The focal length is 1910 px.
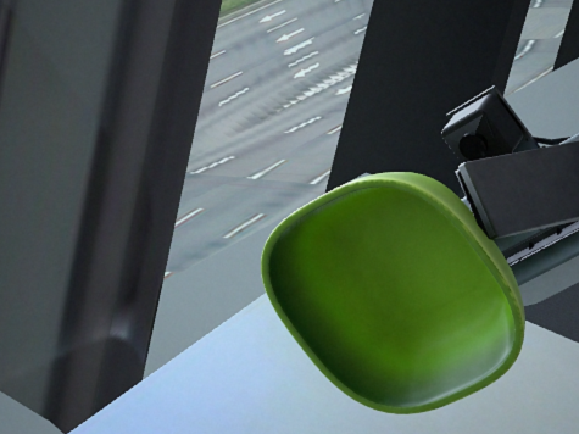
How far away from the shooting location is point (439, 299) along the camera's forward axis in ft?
2.42

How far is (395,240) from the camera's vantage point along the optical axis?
73.3 centimetres

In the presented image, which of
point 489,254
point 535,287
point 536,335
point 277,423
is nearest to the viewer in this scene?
point 489,254

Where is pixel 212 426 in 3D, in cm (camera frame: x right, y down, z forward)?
(-6.0, 16.4, 150.1)

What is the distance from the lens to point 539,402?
1.65 metres

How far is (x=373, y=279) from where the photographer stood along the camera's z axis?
74.6cm

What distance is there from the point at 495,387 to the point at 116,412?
1.174 ft

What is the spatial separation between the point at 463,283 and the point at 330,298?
0.05 metres

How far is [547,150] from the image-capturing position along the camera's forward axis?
2.411 ft

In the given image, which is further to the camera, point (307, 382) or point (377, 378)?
point (307, 382)

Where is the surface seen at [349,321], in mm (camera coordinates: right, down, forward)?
(23, 41, 748)

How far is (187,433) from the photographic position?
4.867 ft

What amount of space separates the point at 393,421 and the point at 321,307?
0.84 meters

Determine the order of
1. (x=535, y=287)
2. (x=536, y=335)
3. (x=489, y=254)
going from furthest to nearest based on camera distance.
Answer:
1. (x=536, y=335)
2. (x=535, y=287)
3. (x=489, y=254)

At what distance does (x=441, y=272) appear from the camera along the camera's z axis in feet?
2.40

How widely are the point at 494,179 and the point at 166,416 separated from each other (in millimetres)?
833

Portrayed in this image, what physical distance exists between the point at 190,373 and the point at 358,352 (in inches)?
32.70

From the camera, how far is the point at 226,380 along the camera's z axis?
1569 mm

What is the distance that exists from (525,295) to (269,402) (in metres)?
0.72

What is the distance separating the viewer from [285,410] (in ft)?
5.08

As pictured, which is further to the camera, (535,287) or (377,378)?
(535,287)

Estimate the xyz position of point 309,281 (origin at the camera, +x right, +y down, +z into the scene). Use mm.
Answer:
(8, 25, 741)

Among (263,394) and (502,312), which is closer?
(502,312)
